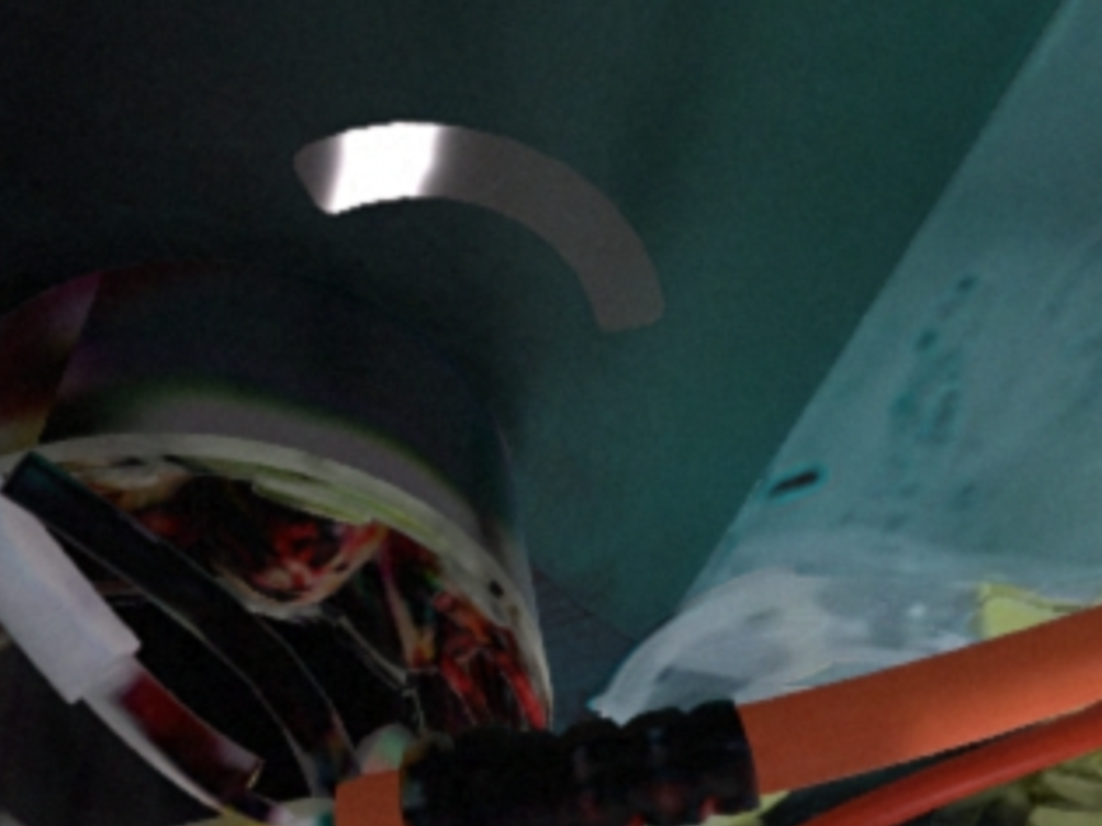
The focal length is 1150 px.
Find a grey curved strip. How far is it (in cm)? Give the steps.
Location: (620, 278)
Edge pixels: (330, 136), (656, 276)
Size in the image = sqrt((656 - 330)**2 + (276 - 136)**2) = 355 px
True size ~ 6.5 cm
Depth = focal length * true size / size in the image = 1150 * 6.5 / 355 = 21.1 cm
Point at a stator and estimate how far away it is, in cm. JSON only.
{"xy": [36, 782], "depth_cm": 20.4}
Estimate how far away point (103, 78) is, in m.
0.19
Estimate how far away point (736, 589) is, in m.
0.27
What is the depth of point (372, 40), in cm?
18.9
